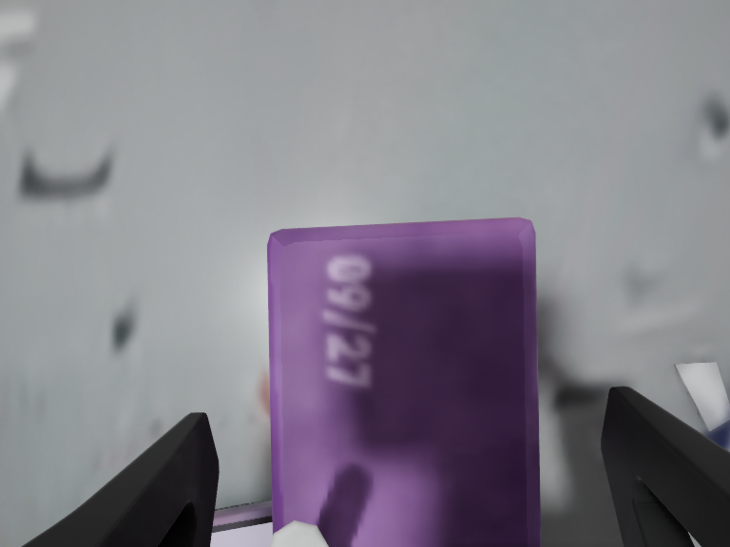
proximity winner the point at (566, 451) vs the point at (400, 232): The point at (400, 232)
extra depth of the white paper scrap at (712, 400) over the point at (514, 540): 10 centimeters
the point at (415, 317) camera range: 10 centimeters
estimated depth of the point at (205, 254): 21 centimeters
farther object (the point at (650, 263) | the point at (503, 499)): The point at (650, 263)
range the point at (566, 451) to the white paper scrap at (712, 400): 5 centimeters
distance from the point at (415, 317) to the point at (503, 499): 3 centimeters
